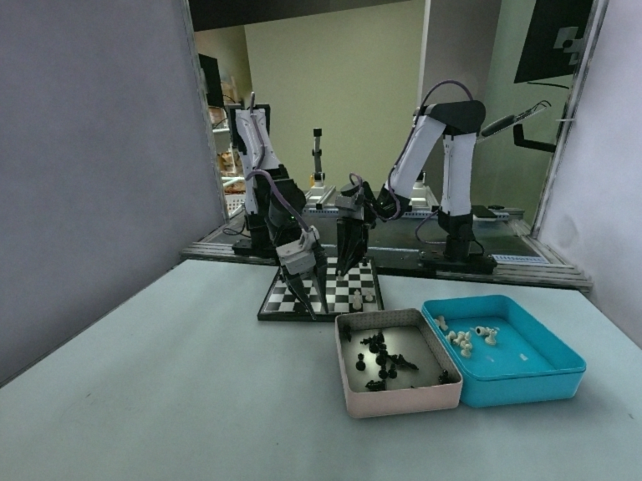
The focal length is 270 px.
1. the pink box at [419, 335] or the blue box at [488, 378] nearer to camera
The blue box
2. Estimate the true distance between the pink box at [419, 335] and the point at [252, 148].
Approx. 506 millimetres
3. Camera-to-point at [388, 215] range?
Approx. 651 millimetres
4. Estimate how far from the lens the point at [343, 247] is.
Approx. 601 millimetres
